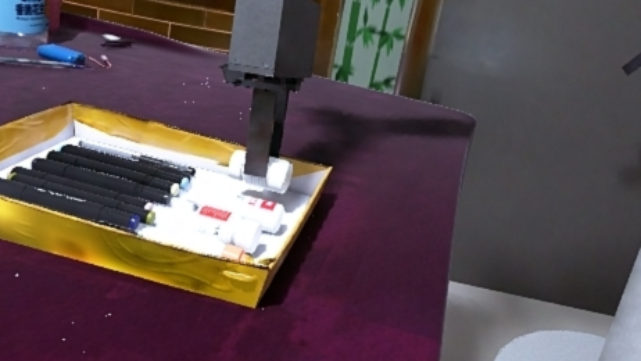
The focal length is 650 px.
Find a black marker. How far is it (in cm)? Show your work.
Location: (67, 190)
Edge pixels: (8, 175), (124, 207)
Size in pixels = √((124 − 8)² + (207 − 175)²) = 120 px
True size ≈ 12.0 cm
Depth = focal length × true size ÷ size in pixels = 650 × 12.0 ÷ 120 = 65.0 cm
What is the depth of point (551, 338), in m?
1.390
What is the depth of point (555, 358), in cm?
132.3
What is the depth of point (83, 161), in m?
0.675
